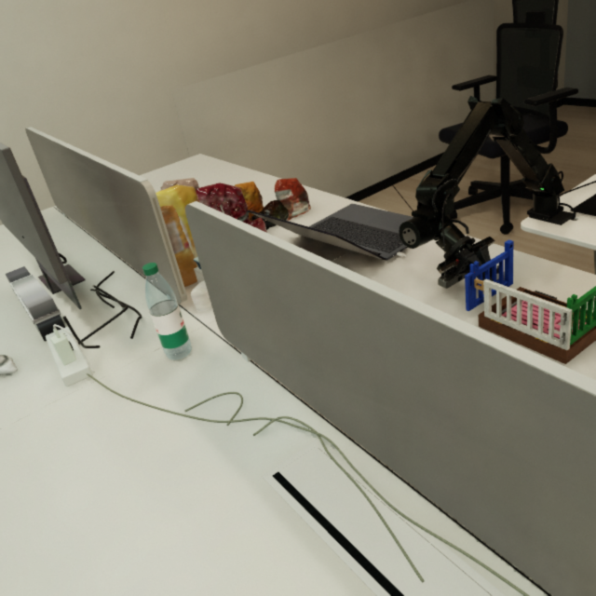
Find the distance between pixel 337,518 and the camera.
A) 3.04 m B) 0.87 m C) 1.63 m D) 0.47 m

B

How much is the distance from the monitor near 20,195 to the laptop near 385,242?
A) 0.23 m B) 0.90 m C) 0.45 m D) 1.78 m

B

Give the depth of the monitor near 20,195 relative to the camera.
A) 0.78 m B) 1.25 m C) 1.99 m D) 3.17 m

B

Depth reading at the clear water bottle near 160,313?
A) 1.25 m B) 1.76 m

A

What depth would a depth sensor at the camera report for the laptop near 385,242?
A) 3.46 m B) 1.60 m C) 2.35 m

B

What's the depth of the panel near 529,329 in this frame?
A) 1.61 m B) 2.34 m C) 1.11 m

C

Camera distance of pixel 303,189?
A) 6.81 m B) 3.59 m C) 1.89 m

C

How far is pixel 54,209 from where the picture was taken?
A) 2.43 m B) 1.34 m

A

